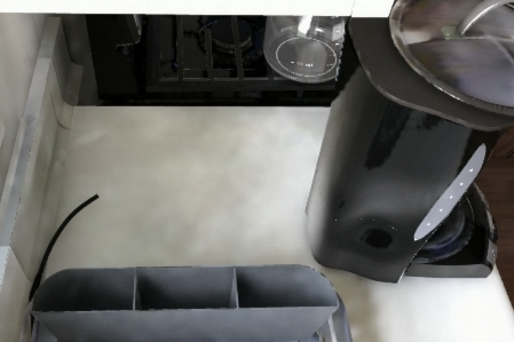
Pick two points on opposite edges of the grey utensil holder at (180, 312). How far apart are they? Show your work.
True size ~ 30.8 cm
Opposite edges: (31, 307), (338, 301)
Size in the image = sqrt((338 - 31)**2 + (307 - 301)**2) = 307 px
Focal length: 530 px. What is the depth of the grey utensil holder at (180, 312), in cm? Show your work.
Distance from the camera = focal length * true size / size in the image = 530 * 30.8 / 307 = 53.2 cm
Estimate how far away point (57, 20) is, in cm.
85.9
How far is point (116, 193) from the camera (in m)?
0.78
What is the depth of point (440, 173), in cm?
51.6
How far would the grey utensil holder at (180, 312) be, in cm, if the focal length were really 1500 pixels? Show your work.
Distance from the camera = focal length * true size / size in the image = 1500 * 30.8 / 307 = 150.5 cm
